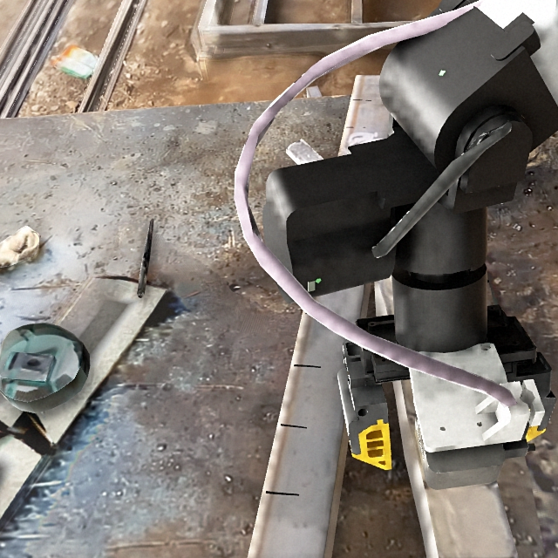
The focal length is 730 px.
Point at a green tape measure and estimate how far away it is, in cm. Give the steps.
Position in the image: (42, 354)
Edge pixels: (32, 413), (52, 324)
Size in the image = √((52 - 32)² + (413 - 324)²) = 91 px
Actual size ≈ 7.7 cm
Distance from the camera = focal length · actual size / size in the image = 730 · 7.7 / 91 = 61.8 cm
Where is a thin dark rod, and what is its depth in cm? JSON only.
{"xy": [144, 274], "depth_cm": 68.9}
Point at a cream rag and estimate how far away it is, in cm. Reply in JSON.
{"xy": [19, 251], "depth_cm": 71.5}
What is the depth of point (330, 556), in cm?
48.0
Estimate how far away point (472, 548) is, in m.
0.436
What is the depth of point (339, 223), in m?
0.377
